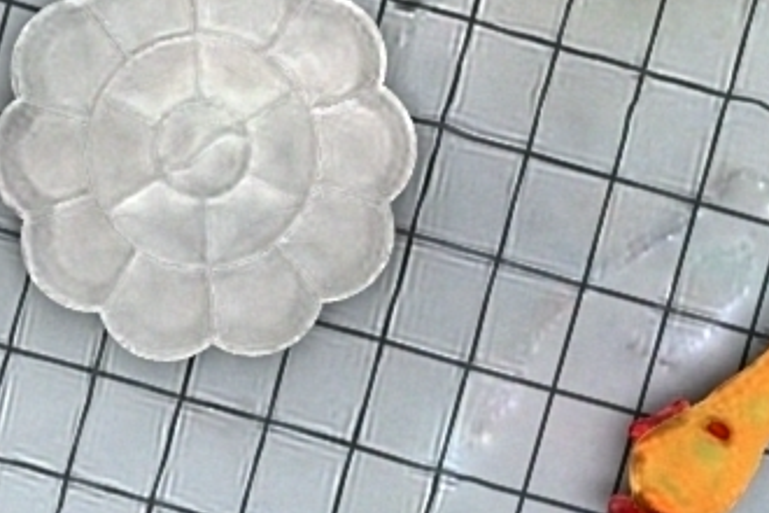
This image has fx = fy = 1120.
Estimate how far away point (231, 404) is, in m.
0.481
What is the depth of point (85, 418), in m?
0.480
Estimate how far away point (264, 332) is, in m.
0.473
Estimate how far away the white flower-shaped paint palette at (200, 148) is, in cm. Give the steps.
Real size: about 17.9 cm
Edges: (24, 28), (380, 272)
Size in the image = sqrt((380 - 24)^2 + (272 - 28)^2) = 432 px
Depth = focal length * real size / size in the image = 1120 * 17.9 / 432 = 46.4 cm
